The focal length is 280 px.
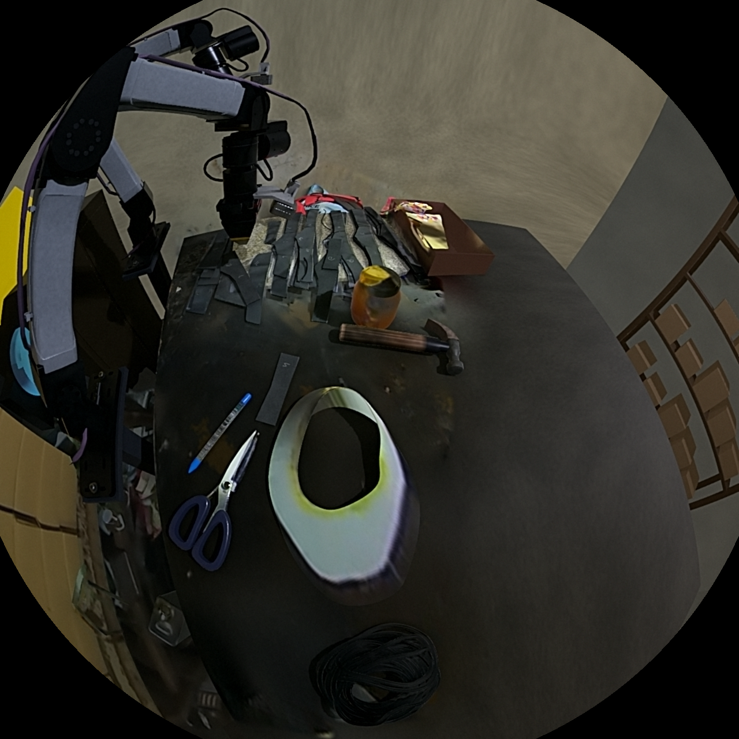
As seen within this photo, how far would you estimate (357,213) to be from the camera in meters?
0.627

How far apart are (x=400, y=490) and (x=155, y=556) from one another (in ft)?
2.865

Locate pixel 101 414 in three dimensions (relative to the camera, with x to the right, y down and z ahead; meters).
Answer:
(-0.364, 0.062, 0.252)

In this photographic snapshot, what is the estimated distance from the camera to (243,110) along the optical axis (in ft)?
0.751

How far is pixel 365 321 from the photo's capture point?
43.1 cm

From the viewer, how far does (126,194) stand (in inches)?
13.03

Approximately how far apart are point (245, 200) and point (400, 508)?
50.2cm

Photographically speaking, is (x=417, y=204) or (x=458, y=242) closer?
(x=417, y=204)

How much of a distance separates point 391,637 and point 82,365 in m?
0.474

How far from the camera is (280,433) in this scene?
33.5cm

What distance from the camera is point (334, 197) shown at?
2.876 ft

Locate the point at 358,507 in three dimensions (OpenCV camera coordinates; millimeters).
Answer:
(-12, 162, 299)

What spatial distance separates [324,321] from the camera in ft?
1.471

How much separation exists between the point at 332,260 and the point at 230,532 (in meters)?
0.478

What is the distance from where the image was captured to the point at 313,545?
273 millimetres

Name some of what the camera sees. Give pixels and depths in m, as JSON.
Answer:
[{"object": "scissors", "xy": [235, 476], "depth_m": 0.301}, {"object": "dark grey strip", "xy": [277, 395], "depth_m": 0.368}, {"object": "orange jar", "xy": [367, 305], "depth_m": 0.403}, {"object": "brown handled hammer", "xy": [360, 336], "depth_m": 0.422}]

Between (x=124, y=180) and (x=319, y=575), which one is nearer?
(x=319, y=575)

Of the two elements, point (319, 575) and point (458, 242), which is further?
point (458, 242)
